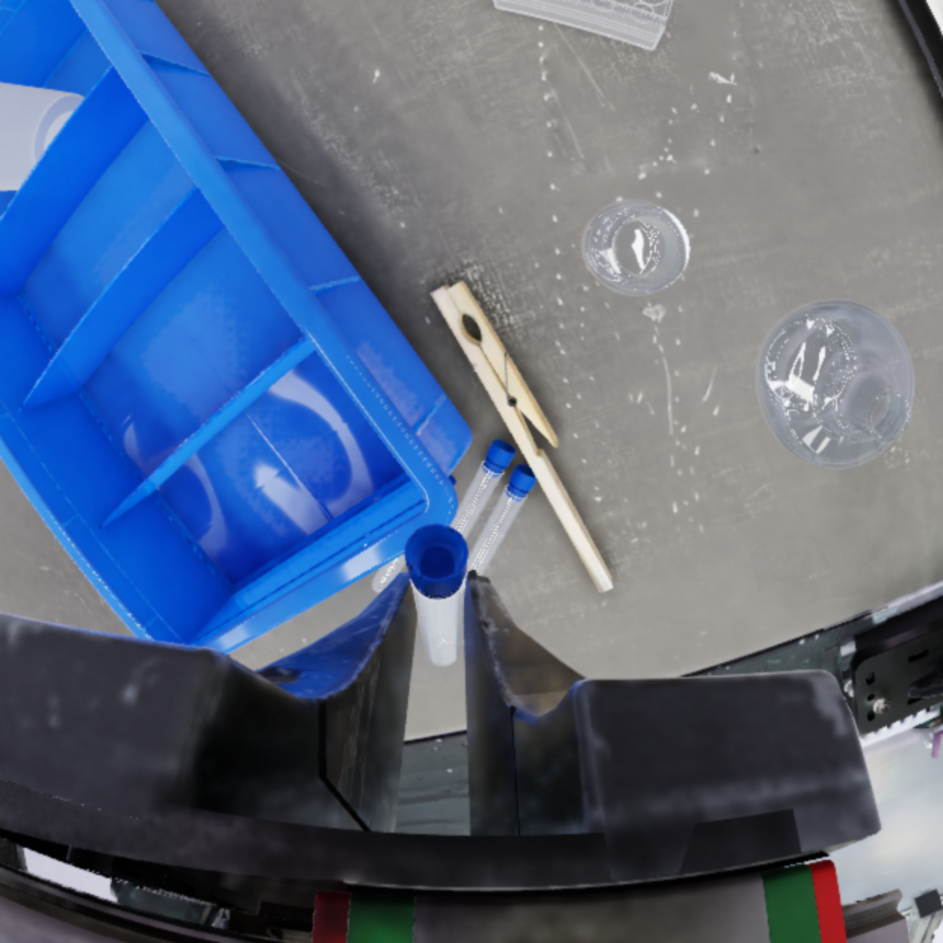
In camera coordinates, the clear container at (x=815, y=371) has a depth of 0.209m.
In the photo, the test tube at (x=484, y=485) is found to the right of the gripper.
The approach depth from the fingertips to the clear test tube rack at (x=605, y=12) is about 0.187m.
Measured against the claw, the wooden test tube clamp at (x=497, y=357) lies right.
To reach the clear test tube rack at (x=605, y=12), the hand has to go right.
